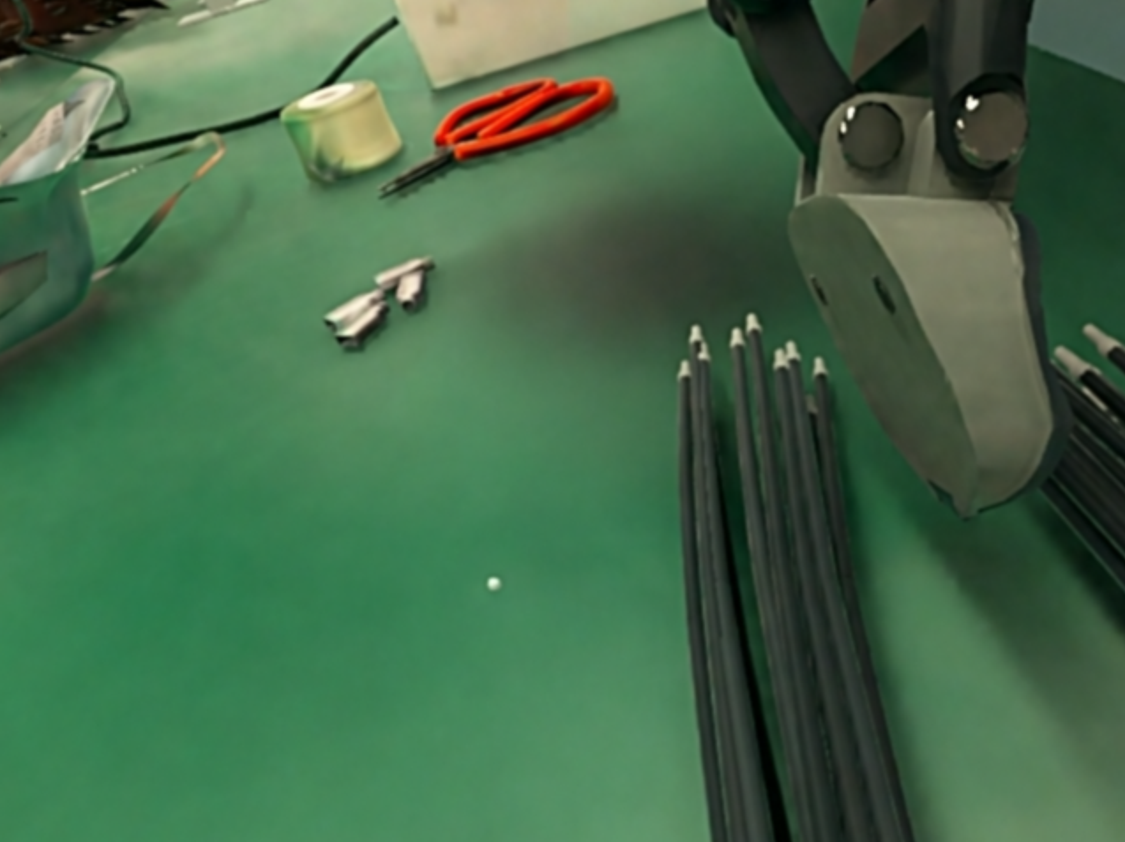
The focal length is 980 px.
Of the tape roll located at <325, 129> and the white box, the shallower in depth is the tape roll.
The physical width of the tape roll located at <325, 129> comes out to 4.5 cm.
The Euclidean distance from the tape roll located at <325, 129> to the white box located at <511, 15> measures 14.9 cm.
